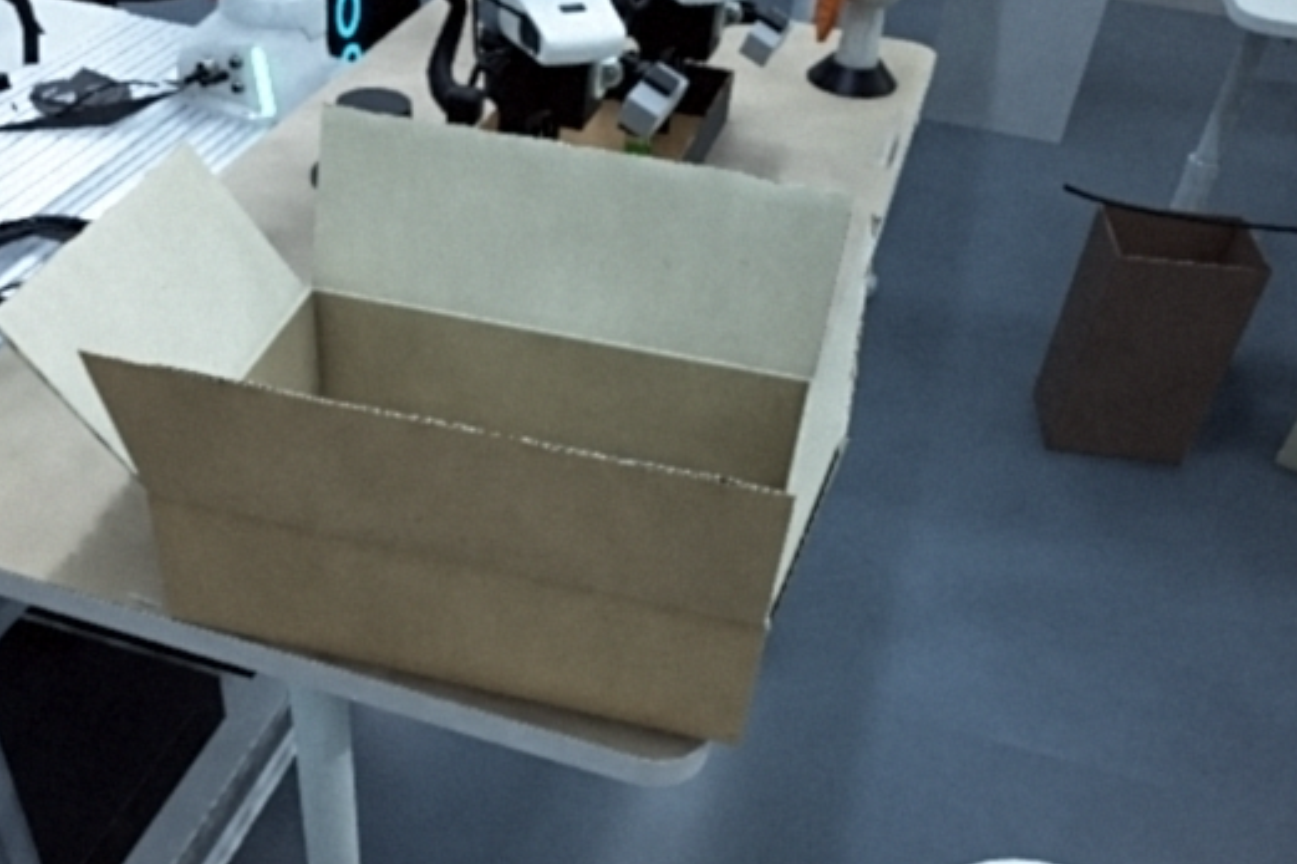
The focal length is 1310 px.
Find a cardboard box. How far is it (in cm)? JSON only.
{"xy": [593, 424], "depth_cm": 91.8}
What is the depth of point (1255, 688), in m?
2.108
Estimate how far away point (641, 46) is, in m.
1.226
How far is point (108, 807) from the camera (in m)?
1.520
